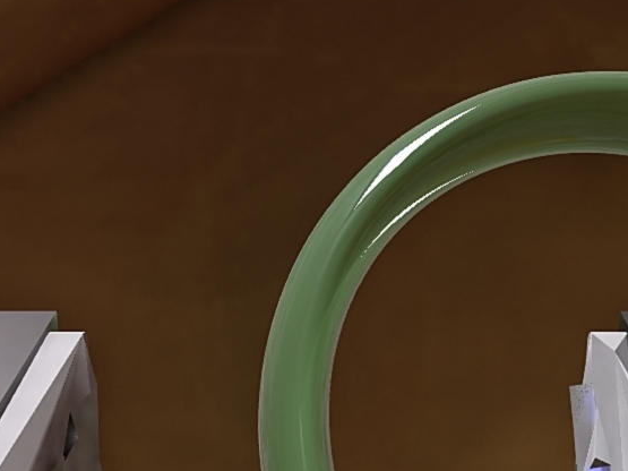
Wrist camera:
<question>What's the depth to the green jade bangle near (377, 196)?
Options: 38.8 cm | 21.4 cm | 6.6 cm | 11.9 cm</question>
<answer>11.9 cm</answer>
<question>Using depth, how far is the green jade bangle near (377, 196) from the spot at pixel (207, 28)?
Options: 2.0 cm | 1.1 cm | 0.6 cm | 3.6 cm</question>
<answer>3.6 cm</answer>
<question>Can you measure the spot at pixel (95, 258) to the spot at pixel (398, 20)?
Options: 1.2 cm | 4.7 cm | 2.3 cm | 9.3 cm</question>
<answer>4.7 cm</answer>
<question>Camera distance of the spot at pixel (209, 233)?
Options: 7.8 cm | 13.3 cm</question>
<answer>13.3 cm</answer>
<question>What is the depth value of the spot at pixel (398, 20)?
Options: 27.3 cm | 7.5 cm | 14.3 cm | 52.1 cm</question>
<answer>14.3 cm</answer>
